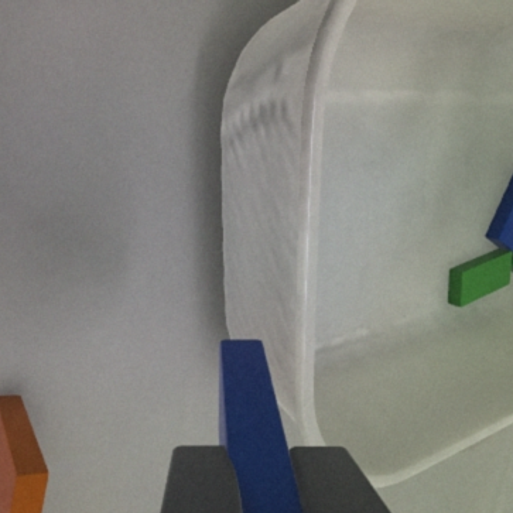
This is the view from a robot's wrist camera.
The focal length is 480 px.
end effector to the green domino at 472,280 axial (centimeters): 18.0
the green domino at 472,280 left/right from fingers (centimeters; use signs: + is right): +12.8
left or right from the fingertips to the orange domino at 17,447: left
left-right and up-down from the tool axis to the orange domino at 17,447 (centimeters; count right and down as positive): (-5.5, +1.9)
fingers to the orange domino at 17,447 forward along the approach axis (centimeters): 5.9
